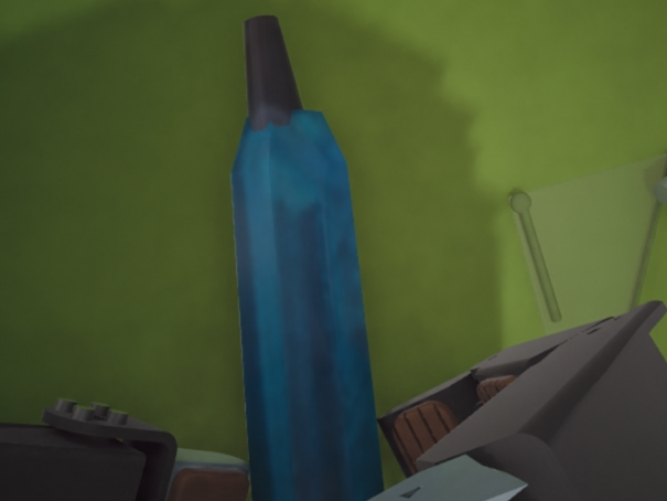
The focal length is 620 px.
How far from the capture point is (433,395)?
13.4cm

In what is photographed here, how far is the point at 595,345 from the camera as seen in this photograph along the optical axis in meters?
0.075

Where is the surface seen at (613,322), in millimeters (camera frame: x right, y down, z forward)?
(39, 10, 88)

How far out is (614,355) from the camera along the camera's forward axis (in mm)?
68

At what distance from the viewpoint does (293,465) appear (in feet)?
0.432

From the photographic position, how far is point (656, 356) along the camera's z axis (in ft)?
0.253

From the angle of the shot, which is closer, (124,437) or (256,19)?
(124,437)

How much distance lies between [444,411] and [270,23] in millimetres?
91

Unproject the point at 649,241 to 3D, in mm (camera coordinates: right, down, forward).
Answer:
(89, -3, 176)

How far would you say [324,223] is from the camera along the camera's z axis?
133mm

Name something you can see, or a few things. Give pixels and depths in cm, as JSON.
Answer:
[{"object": "translucent triangular sheet", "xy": [568, 270], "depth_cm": 17.2}]

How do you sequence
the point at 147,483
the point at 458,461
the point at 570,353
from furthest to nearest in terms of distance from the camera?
the point at 147,483, the point at 570,353, the point at 458,461

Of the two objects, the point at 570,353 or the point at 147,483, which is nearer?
the point at 570,353

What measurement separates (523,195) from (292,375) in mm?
82

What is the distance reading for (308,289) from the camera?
13.2 cm

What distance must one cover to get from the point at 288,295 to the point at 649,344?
0.072 metres

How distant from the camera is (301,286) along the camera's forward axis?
0.432 ft
